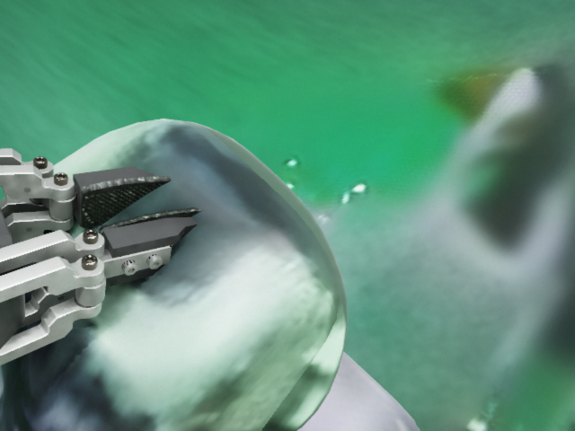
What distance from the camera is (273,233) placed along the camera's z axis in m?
0.23

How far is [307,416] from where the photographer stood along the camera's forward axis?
268 millimetres

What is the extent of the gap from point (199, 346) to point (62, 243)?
0.206 ft

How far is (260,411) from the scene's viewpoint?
249 mm

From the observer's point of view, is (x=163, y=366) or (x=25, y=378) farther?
(x=25, y=378)

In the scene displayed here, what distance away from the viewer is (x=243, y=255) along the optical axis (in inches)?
8.84

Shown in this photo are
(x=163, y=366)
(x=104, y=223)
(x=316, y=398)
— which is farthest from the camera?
(x=316, y=398)

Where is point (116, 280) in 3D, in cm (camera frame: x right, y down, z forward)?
(-6.6, 2.5, 21.7)

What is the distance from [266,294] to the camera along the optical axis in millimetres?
221

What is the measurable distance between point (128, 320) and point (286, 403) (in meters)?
0.08

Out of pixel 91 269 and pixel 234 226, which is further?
pixel 234 226

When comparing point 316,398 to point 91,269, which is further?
point 316,398

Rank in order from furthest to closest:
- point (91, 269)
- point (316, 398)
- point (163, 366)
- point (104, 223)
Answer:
1. point (316, 398)
2. point (104, 223)
3. point (163, 366)
4. point (91, 269)

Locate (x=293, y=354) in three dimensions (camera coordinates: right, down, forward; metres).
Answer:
(0.002, 0.059, 0.238)

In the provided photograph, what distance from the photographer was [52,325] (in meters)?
0.20

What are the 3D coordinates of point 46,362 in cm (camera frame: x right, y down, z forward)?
(-9.9, 6.0, 22.9)

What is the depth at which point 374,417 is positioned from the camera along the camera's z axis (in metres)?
0.46

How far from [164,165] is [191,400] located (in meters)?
0.10

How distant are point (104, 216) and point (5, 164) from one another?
0.04 meters

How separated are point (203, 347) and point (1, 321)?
70 millimetres

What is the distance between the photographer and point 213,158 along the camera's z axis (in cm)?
26.1

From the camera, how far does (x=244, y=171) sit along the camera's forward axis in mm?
262

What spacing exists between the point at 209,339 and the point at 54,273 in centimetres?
6.3
